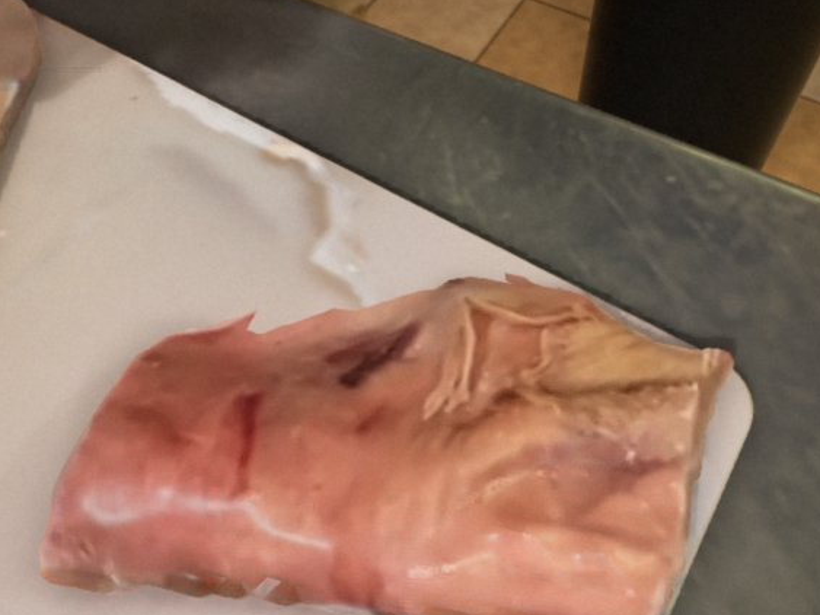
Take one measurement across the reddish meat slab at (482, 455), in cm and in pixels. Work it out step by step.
Actual span ≈ 14.6 cm
Edges: (99, 407), (694, 482)
Span in pixels = √((694 - 99)² + (482 - 407)²) = 600 px
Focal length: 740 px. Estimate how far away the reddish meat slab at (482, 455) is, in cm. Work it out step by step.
Distance from the camera = focal length · actual span / span in pixels = 740 · 14.6 / 600 = 18.0 cm
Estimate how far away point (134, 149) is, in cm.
25.0
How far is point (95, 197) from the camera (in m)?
0.240
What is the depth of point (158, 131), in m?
0.254
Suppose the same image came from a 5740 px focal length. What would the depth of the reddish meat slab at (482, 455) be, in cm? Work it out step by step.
Distance from the camera = focal length · actual span / span in pixels = 5740 · 14.6 / 600 = 139.7 cm
